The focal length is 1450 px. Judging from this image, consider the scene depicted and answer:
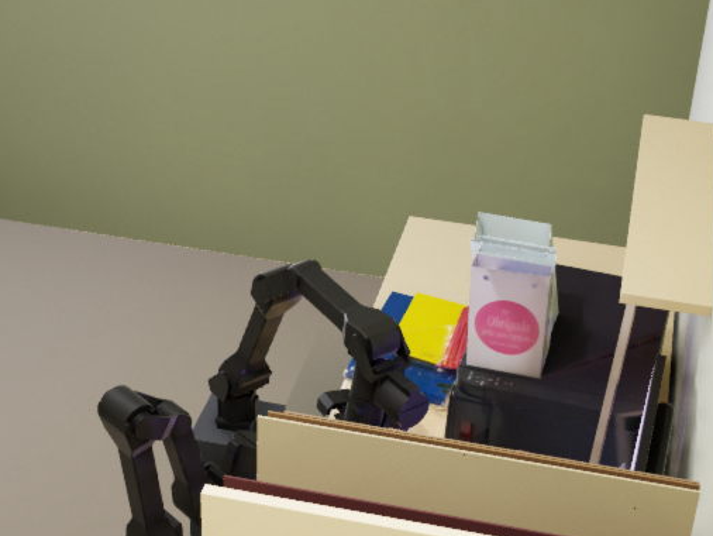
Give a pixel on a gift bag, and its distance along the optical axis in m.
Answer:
(550, 258), 2.433 m

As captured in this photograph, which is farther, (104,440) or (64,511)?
(104,440)

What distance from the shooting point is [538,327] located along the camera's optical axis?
241.8 centimetres

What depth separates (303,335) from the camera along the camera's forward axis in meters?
4.147

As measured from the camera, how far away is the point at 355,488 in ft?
5.312

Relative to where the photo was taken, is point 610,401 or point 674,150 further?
point 674,150

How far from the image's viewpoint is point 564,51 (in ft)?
12.896

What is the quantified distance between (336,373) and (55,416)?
2.514 ft

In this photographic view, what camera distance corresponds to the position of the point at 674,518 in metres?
1.542

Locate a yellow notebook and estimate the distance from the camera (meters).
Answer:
(419,323), 2.806 meters

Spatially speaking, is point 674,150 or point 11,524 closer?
point 674,150

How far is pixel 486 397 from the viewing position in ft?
8.052

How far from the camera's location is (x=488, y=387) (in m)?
2.446

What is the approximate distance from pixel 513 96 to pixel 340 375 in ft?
2.993

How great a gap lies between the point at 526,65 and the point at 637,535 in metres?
2.560

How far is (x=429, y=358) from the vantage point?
106.53 inches

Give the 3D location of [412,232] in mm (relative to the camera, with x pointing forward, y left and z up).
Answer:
(3194, -123, 79)

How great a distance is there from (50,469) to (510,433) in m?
1.538

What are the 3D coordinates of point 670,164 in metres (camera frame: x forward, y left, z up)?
(2.514, -0.545, 0.180)
